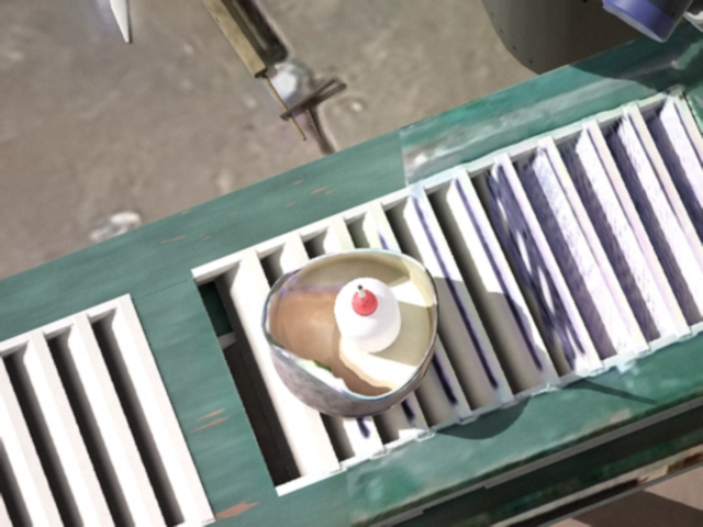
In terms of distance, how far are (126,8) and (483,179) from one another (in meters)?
1.038

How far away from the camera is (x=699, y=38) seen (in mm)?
2595

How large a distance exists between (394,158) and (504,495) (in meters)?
0.322

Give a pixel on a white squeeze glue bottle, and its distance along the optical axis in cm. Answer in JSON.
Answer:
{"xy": [364, 336], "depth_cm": 244.5}

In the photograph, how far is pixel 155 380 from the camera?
2.529 m

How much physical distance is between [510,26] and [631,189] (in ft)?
2.350

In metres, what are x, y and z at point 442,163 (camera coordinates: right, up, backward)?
(0.083, 0.092, -2.572)

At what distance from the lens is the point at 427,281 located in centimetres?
249.9

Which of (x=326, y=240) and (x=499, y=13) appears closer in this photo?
(x=326, y=240)

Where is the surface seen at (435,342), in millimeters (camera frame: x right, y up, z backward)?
(75, -71, -2533)

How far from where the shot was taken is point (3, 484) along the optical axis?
253.9 cm

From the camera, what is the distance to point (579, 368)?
8.314 ft

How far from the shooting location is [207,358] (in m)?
2.536

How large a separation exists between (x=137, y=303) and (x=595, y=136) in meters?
0.444

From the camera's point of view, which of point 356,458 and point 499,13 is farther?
point 499,13

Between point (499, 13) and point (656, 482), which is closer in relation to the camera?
point (656, 482)

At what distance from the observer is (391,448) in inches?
98.99

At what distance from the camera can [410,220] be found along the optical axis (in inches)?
101.17
